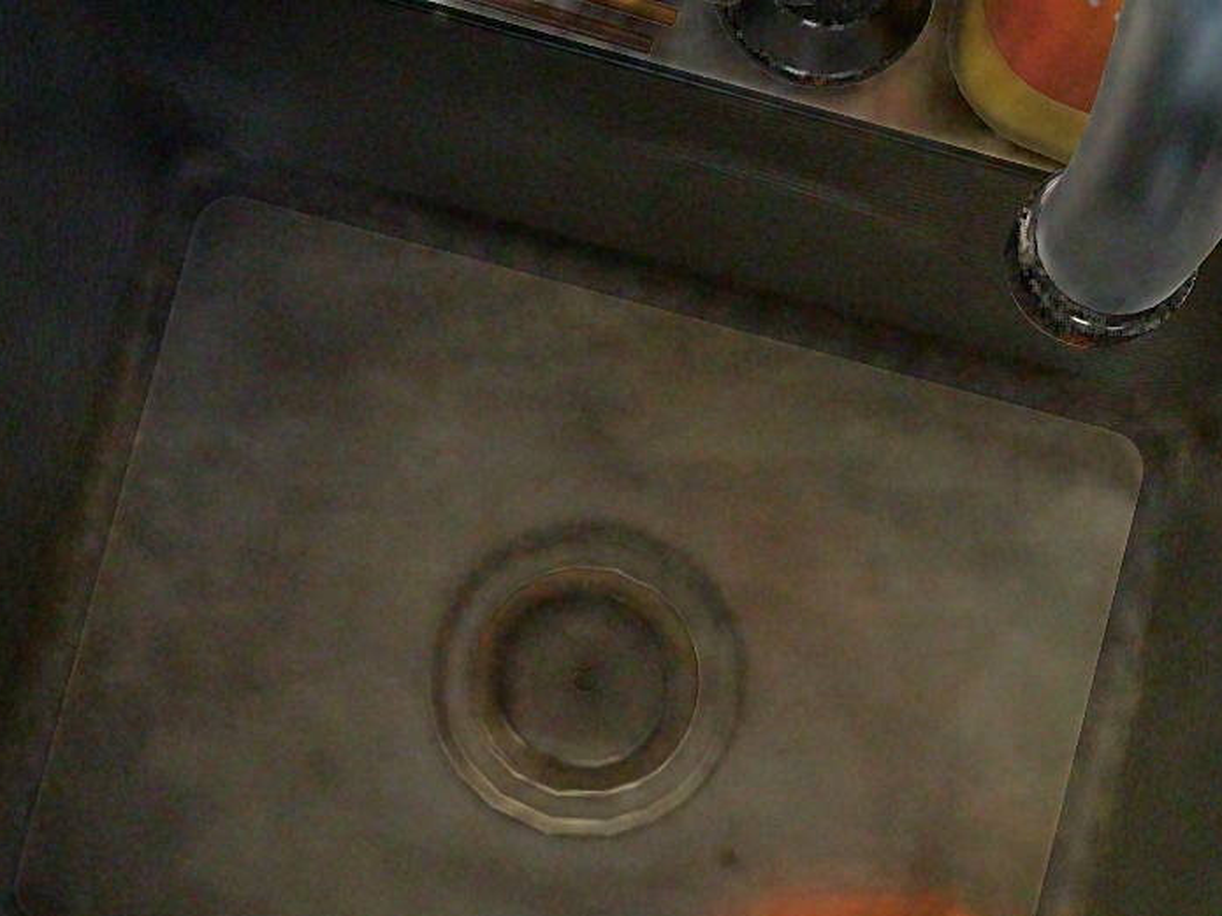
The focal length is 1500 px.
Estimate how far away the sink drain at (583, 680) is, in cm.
55.9
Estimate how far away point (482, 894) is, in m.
0.543
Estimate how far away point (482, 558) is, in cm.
54.8
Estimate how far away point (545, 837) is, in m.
0.546
